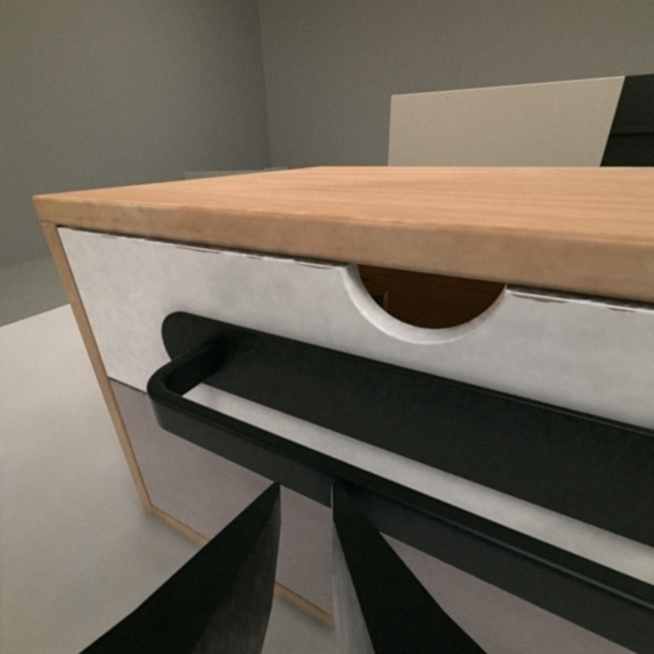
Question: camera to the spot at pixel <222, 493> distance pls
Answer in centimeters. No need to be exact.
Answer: 19 cm.

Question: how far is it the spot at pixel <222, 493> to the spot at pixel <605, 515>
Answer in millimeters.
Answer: I get 160 mm.

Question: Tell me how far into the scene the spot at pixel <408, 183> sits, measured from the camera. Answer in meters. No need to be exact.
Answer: I'd estimate 0.18 m.

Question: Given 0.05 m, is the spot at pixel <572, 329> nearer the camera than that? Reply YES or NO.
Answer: NO

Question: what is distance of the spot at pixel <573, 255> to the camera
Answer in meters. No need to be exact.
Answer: That's 0.07 m.

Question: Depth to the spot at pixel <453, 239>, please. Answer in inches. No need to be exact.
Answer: 3 in.

